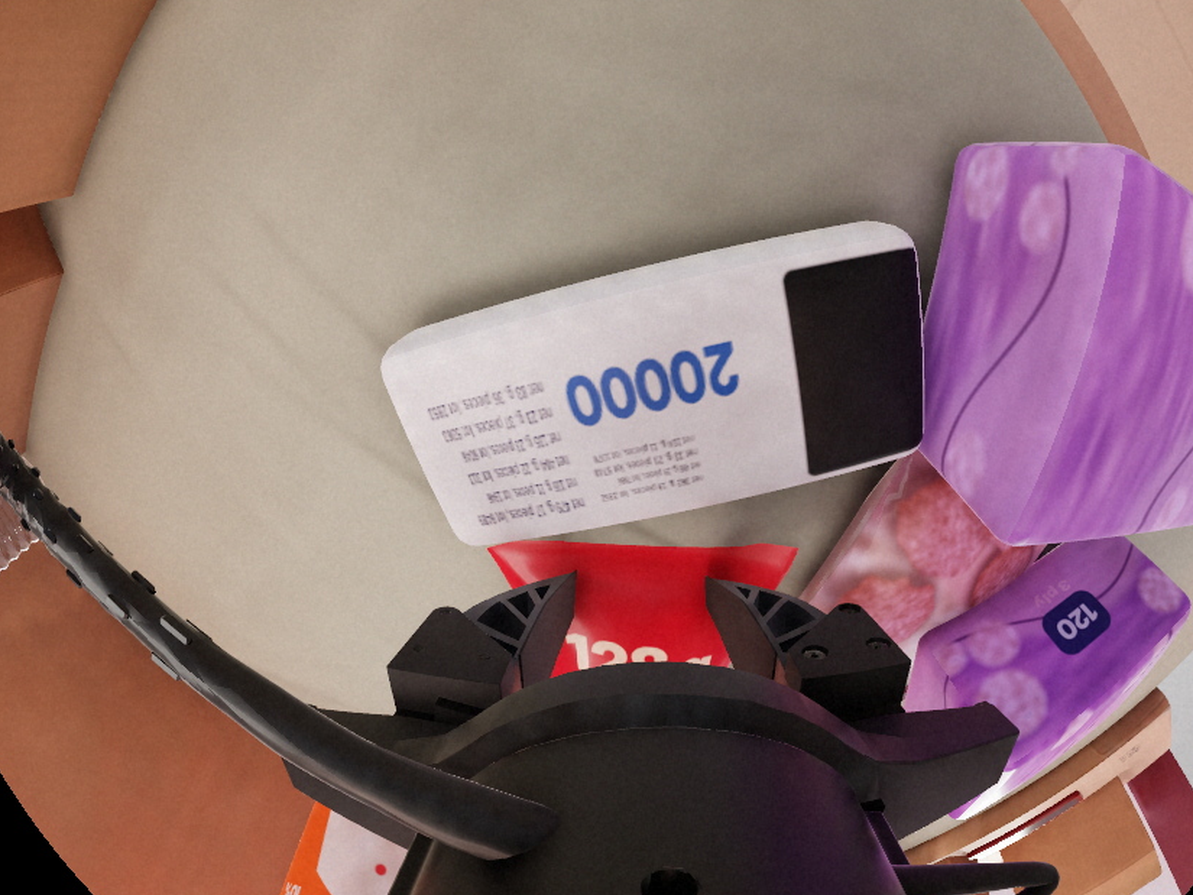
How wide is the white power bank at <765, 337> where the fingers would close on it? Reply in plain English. It measures about 2.6 inches.
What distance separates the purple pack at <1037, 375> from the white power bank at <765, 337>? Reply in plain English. Around 2.6 inches, point to point.
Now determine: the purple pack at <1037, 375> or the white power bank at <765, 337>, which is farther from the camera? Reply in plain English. That's the white power bank.
